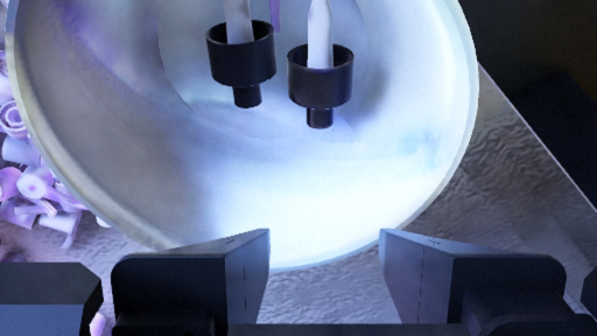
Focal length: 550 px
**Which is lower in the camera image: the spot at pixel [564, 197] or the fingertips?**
The fingertips

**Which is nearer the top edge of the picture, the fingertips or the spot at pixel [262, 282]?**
The fingertips

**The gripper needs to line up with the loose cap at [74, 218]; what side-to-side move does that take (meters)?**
Left 0.14 m

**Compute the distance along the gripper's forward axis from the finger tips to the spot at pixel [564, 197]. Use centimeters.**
10 cm

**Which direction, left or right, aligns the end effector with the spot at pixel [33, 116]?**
Left

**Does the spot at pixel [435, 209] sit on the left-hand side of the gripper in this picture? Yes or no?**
No

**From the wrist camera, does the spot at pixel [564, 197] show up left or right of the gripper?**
Right

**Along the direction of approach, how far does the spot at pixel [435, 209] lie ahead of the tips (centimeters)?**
11 cm

